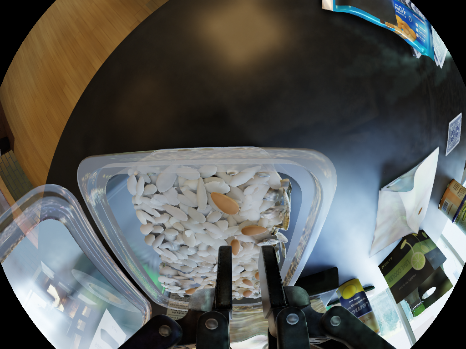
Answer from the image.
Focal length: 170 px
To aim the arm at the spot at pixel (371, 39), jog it eleven centimetres right and fifteen centimetres up.
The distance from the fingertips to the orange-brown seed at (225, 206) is three centimetres.
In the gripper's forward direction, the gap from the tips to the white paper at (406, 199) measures four centimetres.
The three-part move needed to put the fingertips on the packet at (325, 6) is six centimetres right, seventeen centimetres up and six centimetres forward.
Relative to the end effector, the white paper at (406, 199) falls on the right.
